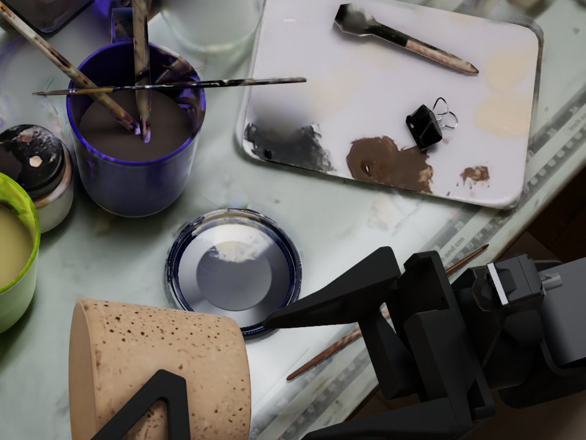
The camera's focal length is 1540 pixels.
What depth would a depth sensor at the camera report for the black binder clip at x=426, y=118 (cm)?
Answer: 105.0 cm
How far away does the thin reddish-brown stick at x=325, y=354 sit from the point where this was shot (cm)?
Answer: 99.4 cm
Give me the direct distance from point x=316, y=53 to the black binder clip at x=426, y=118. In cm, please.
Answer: 9.2 cm
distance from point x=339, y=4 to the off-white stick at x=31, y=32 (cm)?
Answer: 27.0 cm
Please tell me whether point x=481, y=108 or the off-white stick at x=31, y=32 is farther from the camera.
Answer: Point x=481, y=108
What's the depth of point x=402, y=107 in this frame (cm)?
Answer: 106.7 cm
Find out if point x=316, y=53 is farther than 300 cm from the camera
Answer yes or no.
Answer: No
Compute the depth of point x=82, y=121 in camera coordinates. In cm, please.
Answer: 98.9 cm
